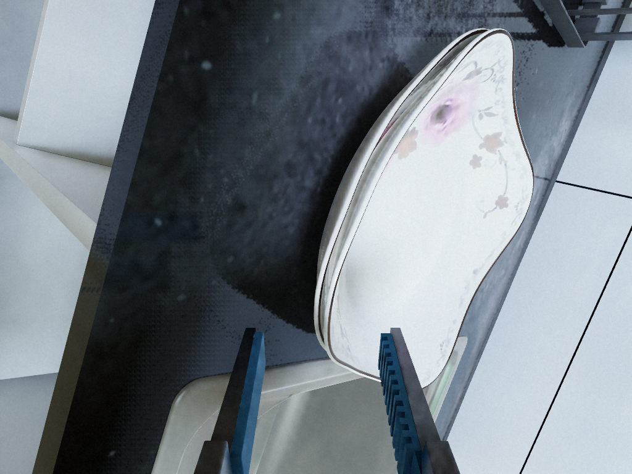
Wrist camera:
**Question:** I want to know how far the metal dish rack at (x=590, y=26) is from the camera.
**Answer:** The camera is 0.358 metres from the metal dish rack at (x=590, y=26).

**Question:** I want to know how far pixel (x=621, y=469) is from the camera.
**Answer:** The camera is 0.418 metres from pixel (x=621, y=469).

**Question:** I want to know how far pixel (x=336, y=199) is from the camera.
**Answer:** The camera is 0.181 metres from pixel (x=336, y=199).

